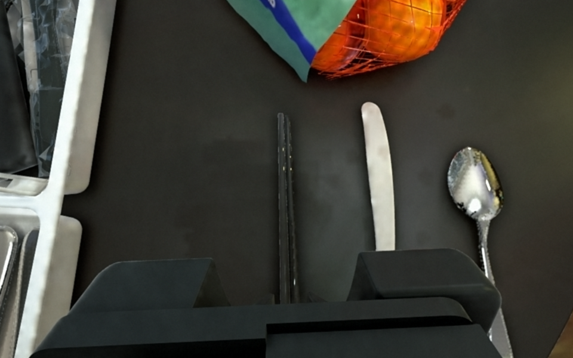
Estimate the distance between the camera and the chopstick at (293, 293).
17.9 cm

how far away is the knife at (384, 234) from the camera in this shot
18.5 cm

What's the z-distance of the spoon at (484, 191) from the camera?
18.0 cm

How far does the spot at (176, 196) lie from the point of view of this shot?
19.7 cm

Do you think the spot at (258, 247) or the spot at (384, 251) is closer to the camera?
The spot at (384, 251)

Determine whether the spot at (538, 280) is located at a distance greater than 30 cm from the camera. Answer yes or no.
No

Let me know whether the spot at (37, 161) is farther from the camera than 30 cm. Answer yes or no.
No

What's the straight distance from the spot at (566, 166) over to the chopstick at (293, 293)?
20.8 cm

